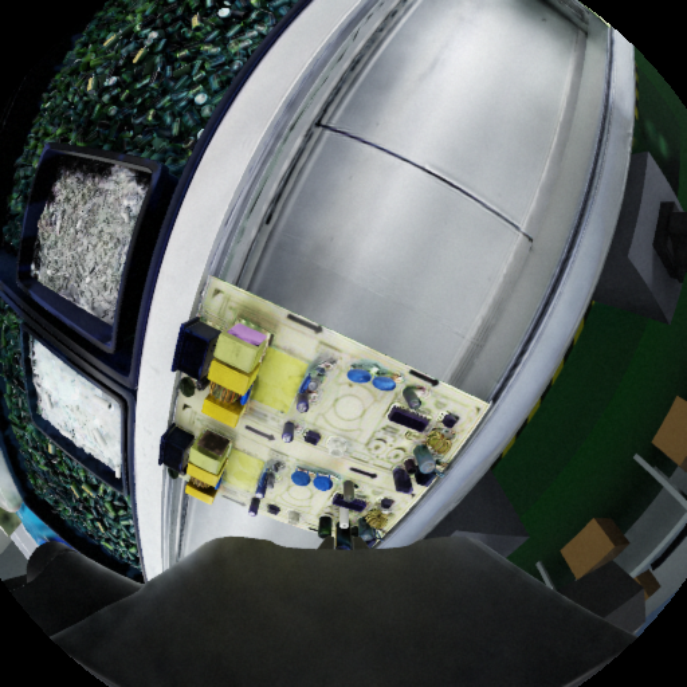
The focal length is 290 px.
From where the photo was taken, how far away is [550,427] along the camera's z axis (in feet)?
3.342

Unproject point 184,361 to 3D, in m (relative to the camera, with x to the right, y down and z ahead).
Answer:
(-0.067, 0.008, 0.109)

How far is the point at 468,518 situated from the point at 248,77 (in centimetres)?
41.7

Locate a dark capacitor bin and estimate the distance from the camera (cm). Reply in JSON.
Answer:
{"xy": [117, 366], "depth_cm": 12.6}

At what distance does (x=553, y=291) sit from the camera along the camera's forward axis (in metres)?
0.113

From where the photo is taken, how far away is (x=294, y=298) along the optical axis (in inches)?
6.76

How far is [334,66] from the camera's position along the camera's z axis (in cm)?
9.9

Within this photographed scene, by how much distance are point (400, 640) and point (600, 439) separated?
6.014 feet

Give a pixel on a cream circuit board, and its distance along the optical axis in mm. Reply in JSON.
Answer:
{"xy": [353, 427], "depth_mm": 133}

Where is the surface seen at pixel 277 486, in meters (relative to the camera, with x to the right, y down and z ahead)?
(-0.038, 0.081, 0.146)

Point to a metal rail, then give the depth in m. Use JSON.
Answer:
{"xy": [507, 387], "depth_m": 0.123}

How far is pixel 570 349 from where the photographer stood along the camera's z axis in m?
0.910

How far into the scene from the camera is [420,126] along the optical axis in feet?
0.455

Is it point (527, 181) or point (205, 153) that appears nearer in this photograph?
point (205, 153)

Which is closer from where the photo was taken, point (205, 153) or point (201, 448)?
point (205, 153)

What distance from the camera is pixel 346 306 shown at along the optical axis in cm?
17.3

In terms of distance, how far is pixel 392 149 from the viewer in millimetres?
144

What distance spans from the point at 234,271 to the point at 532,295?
15.7 cm

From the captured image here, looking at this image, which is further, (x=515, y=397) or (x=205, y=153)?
(x=515, y=397)

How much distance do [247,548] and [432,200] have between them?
18.1 cm
